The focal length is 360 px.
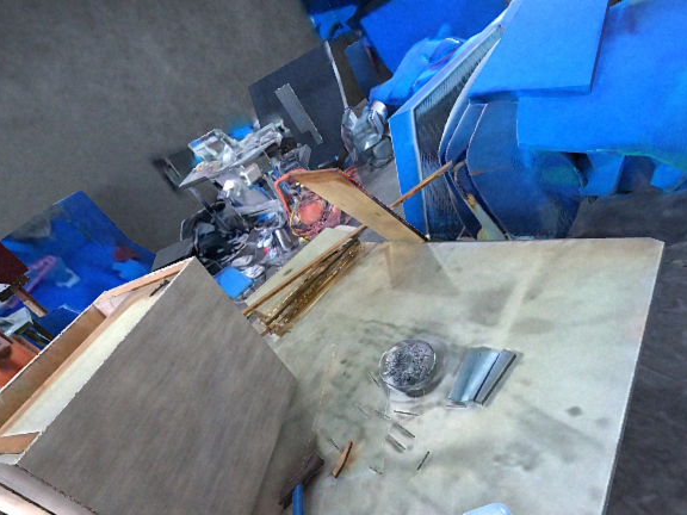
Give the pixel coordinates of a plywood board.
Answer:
(339, 192)

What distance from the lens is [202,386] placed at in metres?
0.643

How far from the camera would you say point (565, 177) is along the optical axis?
153.0cm

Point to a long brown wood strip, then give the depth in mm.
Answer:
(285, 281), 1142 mm

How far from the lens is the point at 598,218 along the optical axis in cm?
162.5

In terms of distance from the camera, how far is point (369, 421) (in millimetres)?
713

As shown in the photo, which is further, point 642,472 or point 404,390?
point 642,472

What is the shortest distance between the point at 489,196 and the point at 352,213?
0.568 m

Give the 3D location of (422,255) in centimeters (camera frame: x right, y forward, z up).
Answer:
(22.7, 107.1, 0.5)

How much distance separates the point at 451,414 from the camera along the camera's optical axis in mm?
651

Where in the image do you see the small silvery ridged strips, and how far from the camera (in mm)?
[490,363], 682 mm

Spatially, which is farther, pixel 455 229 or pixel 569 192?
pixel 455 229

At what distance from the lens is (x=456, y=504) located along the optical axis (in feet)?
1.768

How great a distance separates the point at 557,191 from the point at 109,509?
5.668ft

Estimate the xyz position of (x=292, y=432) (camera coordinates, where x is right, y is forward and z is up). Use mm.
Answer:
(-110, 775, -375)

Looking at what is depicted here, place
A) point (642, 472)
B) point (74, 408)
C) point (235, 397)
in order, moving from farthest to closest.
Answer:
point (642, 472) → point (235, 397) → point (74, 408)

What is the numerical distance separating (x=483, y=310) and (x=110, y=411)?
710 millimetres

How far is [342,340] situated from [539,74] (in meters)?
1.201

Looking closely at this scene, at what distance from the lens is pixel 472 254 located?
3.187 feet

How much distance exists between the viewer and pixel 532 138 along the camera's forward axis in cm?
123.8

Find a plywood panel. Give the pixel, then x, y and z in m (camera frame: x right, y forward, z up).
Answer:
(322, 242), at (-0.075, 1.270, 0.052)
